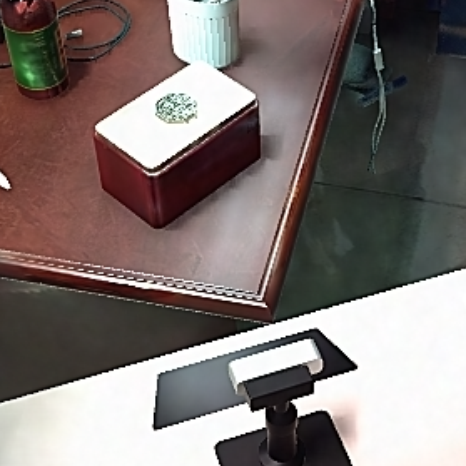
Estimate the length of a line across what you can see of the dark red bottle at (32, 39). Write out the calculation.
Actual span ≈ 5.9 cm
Edges: (8, 45), (61, 34)
Span in pixels = √((61 - 8)² + (45 - 34)²) = 54 px
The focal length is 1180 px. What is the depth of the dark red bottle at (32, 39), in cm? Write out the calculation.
Distance from the camera = focal length × actual span / span in pixels = 1180 × 5.9 / 54 = 128.9 cm
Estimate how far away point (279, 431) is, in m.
1.00
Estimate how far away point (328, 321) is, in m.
1.16
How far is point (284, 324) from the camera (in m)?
1.16
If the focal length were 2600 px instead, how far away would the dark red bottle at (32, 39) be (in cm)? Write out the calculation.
Distance from the camera = focal length × actual span / span in pixels = 2600 × 5.9 / 54 = 284.1 cm
